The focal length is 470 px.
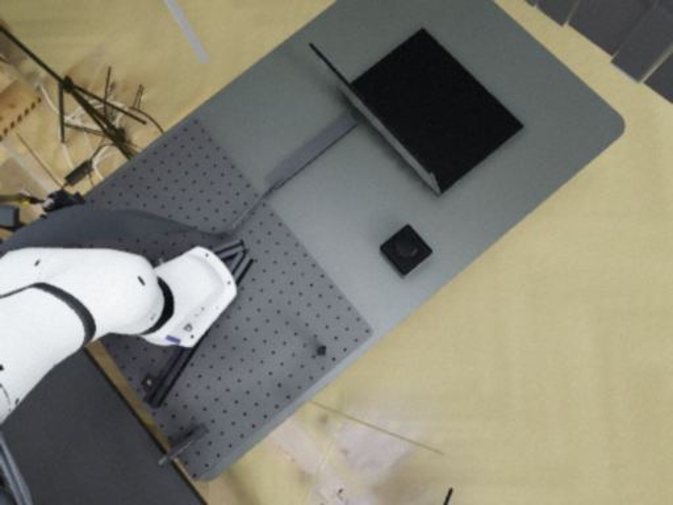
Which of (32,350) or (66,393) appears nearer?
(32,350)

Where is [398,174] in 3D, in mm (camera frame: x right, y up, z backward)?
(140, 176, -1061)

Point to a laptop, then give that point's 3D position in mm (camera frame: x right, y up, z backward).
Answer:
(423, 130), at (196, 273, -1060)

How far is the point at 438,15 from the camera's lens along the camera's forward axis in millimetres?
1140

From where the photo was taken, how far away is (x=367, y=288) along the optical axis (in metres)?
1.01

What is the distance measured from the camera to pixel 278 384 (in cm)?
97.1

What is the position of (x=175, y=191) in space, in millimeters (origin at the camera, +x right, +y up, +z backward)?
(-369, 140, -1082)

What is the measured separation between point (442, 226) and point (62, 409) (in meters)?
0.91

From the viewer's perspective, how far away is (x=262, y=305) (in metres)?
1.01

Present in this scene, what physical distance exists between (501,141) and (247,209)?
0.58m

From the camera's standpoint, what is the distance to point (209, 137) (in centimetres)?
110.5

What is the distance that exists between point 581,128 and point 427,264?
46.4 cm

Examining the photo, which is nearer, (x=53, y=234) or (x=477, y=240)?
(x=53, y=234)

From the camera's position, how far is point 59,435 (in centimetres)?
100.4

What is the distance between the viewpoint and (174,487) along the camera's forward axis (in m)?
0.96

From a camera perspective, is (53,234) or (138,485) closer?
(53,234)

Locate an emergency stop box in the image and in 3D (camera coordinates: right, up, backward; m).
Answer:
(413,251), at (0.152, 0.001, -0.934)

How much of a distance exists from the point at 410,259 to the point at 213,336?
0.45 meters

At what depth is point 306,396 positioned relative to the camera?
973 mm
